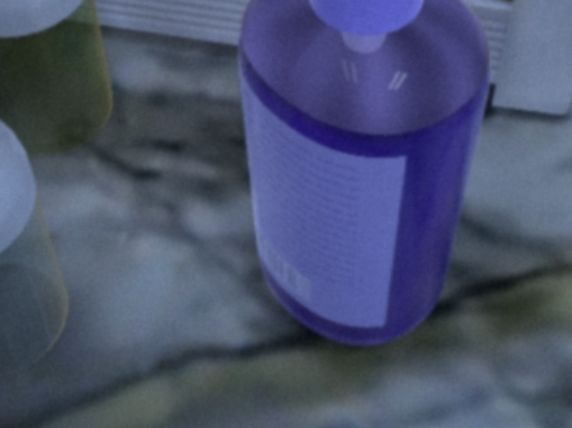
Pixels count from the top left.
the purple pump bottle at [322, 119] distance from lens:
29.0 centimeters
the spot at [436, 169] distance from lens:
30.7 centimeters
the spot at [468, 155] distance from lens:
31.8 centimeters
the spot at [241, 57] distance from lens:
31.0 centimeters
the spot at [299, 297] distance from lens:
37.7 centimeters
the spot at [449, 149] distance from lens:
30.2 centimeters
